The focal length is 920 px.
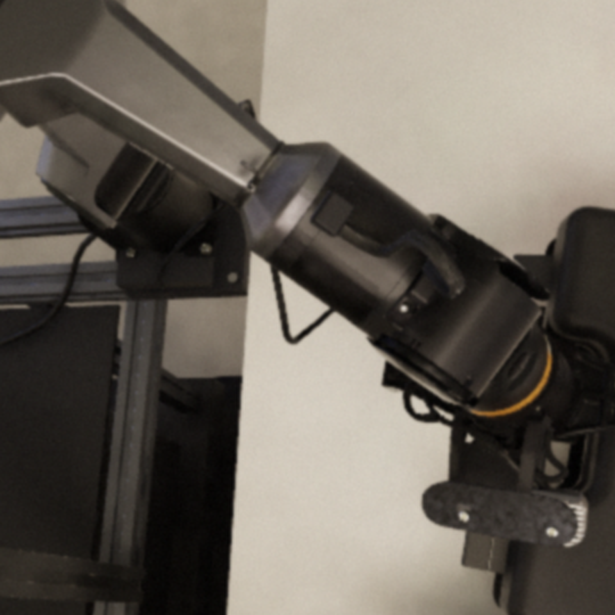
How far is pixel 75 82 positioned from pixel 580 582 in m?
0.412

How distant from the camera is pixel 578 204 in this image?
74.9 centimetres

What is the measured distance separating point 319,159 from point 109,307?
0.516 metres

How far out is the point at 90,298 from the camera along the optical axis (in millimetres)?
865

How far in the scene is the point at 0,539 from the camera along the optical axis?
2.668 feet

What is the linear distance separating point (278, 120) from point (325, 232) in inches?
18.77

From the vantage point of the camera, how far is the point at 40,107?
15.47 inches

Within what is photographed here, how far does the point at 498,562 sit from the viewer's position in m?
0.597

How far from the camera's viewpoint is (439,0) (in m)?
0.832

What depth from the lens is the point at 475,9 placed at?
0.821 metres

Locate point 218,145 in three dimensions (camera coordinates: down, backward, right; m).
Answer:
(-0.068, -0.387, -0.038)

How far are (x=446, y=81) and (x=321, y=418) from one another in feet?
1.000

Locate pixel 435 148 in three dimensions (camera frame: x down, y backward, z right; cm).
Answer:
(-13.1, -79.2, 10.5)

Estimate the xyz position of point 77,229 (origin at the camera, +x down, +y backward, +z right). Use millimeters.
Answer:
(-77, -893, -226)

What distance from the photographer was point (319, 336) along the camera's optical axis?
0.768 meters

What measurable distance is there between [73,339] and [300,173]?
532 mm

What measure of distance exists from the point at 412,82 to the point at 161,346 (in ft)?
1.073

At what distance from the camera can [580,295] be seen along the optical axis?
596 millimetres
